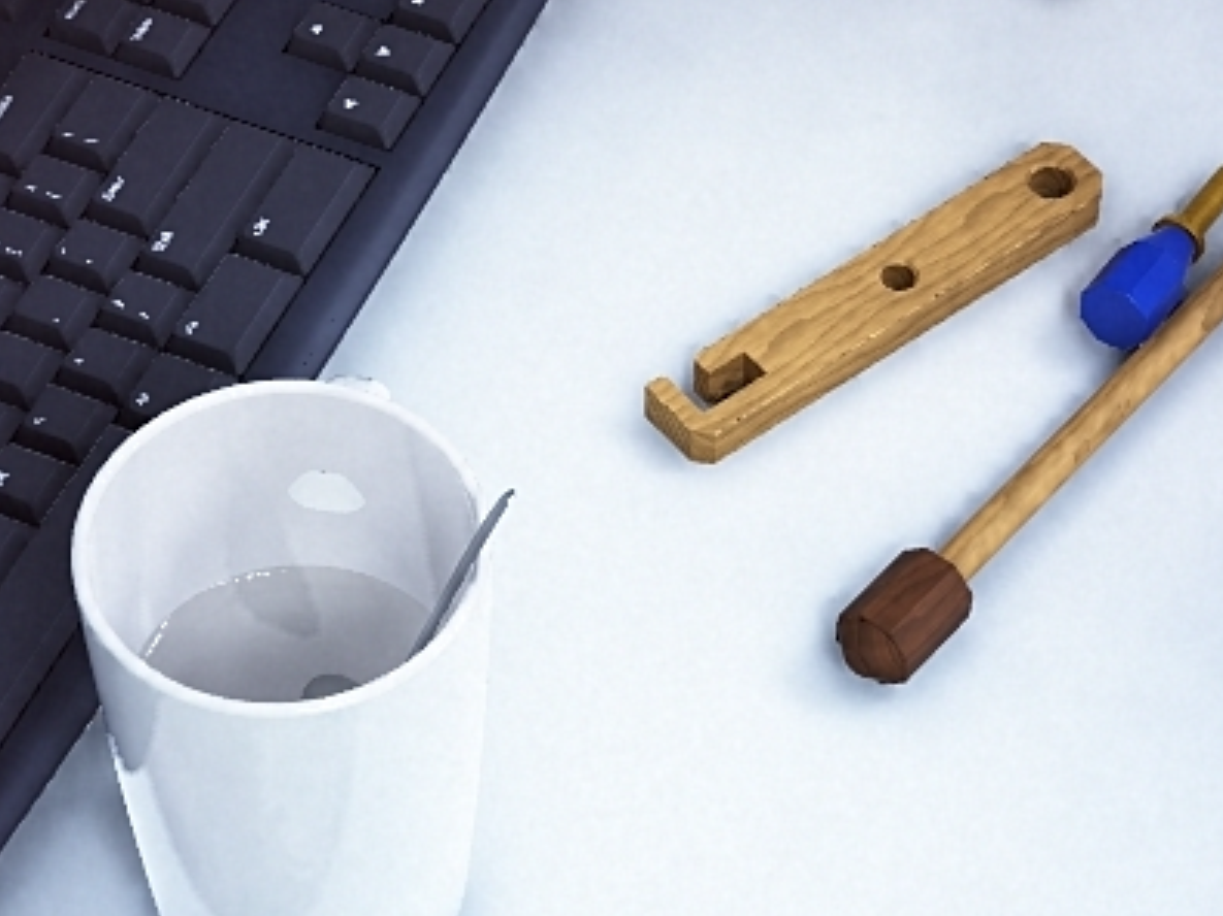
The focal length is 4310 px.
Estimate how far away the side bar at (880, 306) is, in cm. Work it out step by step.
Real span ≈ 2.4 cm
Opposite edges: (851, 259), (903, 343)
Apparent span = √((903 - 851)² + (343 - 259)²) = 99 px
Depth = focal length × real span / apparent span = 4310 × 2.4 / 99 = 104.5 cm
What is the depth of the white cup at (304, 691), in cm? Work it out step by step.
Real span ≈ 7.8 cm
Opposite edges: (95, 691), (485, 691)
Apparent span = 485 - 95 = 390 px
Depth = focal length × real span / apparent span = 4310 × 7.8 / 390 = 86.2 cm
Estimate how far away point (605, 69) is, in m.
1.103
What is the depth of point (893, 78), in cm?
110.4
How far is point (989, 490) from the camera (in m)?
1.027
